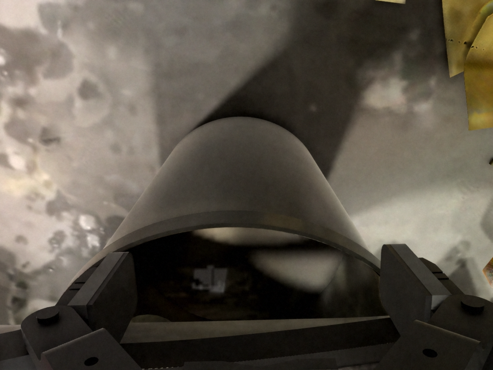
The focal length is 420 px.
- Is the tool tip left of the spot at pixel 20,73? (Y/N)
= N
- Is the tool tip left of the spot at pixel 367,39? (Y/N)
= Y
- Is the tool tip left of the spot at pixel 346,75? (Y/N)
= Y
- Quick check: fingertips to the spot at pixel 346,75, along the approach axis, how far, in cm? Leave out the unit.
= 23.0
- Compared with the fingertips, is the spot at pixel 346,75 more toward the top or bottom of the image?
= top
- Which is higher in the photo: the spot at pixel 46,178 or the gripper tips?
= the spot at pixel 46,178
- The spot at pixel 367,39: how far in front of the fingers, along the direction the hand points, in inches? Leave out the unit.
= 8.8
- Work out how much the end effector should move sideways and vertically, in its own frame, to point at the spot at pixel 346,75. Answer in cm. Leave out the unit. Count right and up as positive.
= [7.8, 6.7]
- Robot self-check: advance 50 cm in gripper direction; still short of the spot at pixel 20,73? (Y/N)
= N
